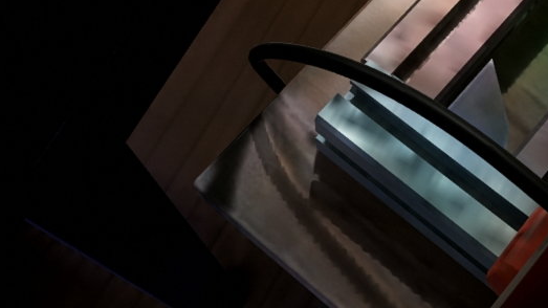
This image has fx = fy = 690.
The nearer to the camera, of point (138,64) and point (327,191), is point (327,191).
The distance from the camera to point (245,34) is 1.206 m.
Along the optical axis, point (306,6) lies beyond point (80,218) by 0.795 m.
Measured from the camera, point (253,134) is 0.334 m away.
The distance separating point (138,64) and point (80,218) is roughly 0.099 m.
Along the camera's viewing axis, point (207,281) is 0.774 m out.
